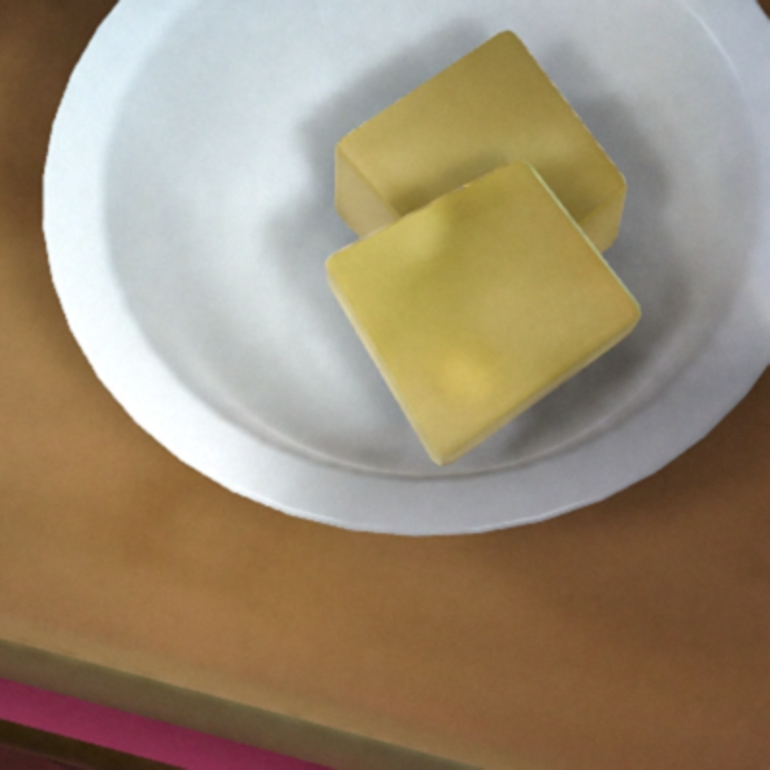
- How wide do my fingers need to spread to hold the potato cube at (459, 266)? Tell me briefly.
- About 30 millimeters.
